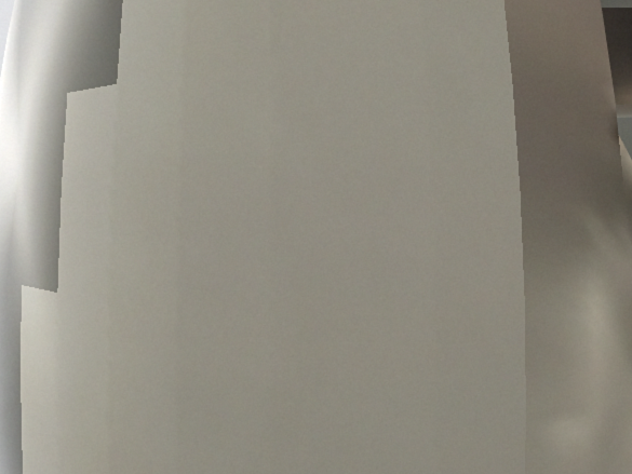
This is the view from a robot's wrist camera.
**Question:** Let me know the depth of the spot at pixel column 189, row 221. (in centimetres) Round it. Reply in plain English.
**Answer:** Along the camera's viewing axis, the spot at pixel column 189, row 221 is 9 cm out.

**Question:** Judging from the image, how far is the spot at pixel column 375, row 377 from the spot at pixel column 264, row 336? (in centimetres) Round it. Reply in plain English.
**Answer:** A string stretched from the spot at pixel column 375, row 377 to the spot at pixel column 264, row 336 would measure 1 cm.

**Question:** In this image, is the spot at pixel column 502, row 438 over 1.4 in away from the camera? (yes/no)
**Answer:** yes

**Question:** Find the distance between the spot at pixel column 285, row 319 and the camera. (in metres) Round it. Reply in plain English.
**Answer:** The depth of the spot at pixel column 285, row 319 is 0.09 m.

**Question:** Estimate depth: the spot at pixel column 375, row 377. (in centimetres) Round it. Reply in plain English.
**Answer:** The spot at pixel column 375, row 377 has a depth from the camera of 9 cm.

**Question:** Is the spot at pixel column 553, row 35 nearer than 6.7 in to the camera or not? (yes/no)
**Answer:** yes

